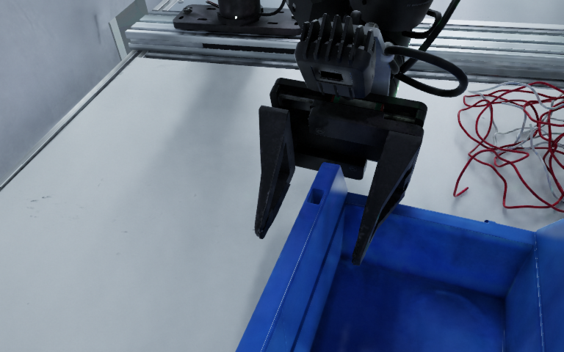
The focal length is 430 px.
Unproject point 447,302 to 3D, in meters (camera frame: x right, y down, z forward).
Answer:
(0.120, 0.092, 0.311)

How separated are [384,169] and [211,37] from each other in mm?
467

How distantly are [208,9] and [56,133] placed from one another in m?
0.31

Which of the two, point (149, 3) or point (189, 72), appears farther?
point (149, 3)

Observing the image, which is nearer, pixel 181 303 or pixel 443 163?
pixel 181 303

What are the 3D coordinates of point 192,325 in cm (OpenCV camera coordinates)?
(-6.5, 10.8, 31.0)

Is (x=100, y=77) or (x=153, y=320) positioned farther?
(x=100, y=77)

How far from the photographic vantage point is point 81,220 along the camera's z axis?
392 millimetres

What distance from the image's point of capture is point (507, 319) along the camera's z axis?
0.967 ft

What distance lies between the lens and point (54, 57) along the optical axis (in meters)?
0.55

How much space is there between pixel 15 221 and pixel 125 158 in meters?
0.12

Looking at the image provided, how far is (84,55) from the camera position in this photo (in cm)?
59.9

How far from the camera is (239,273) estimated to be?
0.34 meters

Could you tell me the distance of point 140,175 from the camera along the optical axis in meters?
0.43

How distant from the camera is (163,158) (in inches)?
17.78

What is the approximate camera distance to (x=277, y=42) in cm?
61.8

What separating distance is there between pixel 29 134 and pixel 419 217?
46.4 cm

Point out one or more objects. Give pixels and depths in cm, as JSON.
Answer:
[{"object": "red cable", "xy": [471, 152], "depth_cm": 43.3}, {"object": "white cable", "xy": [536, 152], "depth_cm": 38.9}]
